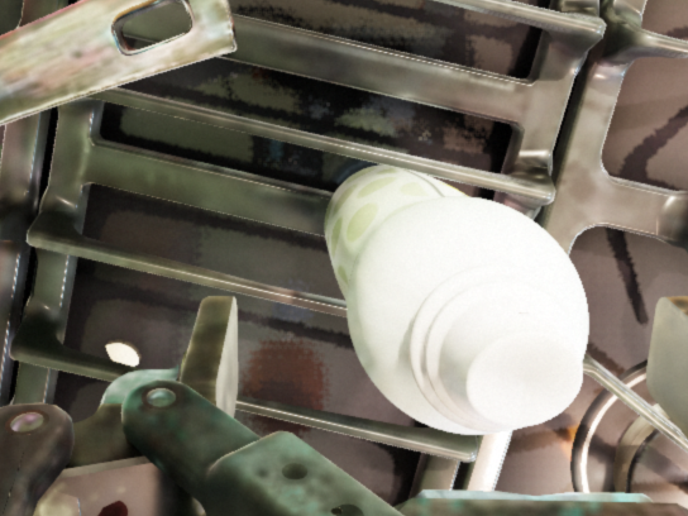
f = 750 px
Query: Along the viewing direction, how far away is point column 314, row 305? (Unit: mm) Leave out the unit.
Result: 303
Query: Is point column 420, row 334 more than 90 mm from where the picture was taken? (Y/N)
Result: Y
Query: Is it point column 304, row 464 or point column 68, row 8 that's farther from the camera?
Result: point column 68, row 8
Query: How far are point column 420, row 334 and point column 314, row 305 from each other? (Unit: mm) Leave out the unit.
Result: 162
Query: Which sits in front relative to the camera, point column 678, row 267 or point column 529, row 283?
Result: point column 529, row 283
